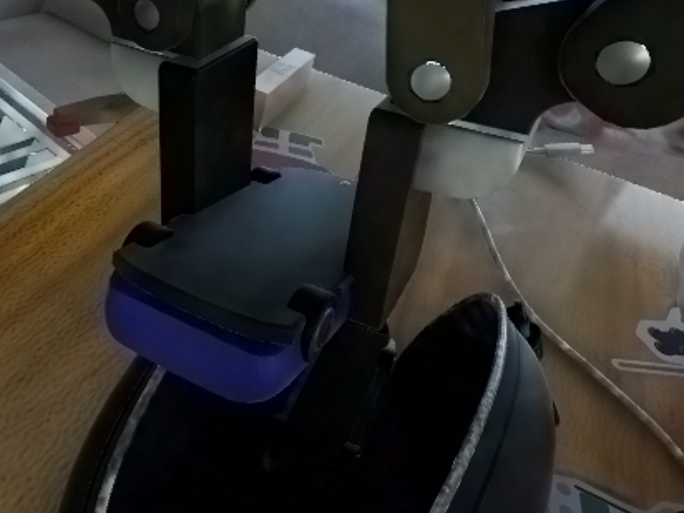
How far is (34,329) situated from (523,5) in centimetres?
20.9

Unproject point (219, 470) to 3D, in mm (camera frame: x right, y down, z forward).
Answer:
(-40, 66, 214)

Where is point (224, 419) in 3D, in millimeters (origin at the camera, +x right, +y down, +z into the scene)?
(-41, 53, 225)

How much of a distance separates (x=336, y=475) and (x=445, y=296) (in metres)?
0.13

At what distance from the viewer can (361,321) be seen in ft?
0.36

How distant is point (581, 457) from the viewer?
271mm

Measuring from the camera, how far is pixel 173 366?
93mm

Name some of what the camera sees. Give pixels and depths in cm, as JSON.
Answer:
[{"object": "toy car", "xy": [269, 286], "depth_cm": 9.7}, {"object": "wooden block", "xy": [294, 63], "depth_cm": 40.2}]

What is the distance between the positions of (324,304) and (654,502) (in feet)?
0.71

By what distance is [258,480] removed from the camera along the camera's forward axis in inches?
8.43

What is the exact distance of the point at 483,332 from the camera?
24.6 cm

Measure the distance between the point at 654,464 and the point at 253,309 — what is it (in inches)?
9.18

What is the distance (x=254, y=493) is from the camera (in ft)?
0.69

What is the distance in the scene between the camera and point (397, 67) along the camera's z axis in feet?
0.27

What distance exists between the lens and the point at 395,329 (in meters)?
0.29

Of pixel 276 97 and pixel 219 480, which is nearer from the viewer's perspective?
pixel 219 480
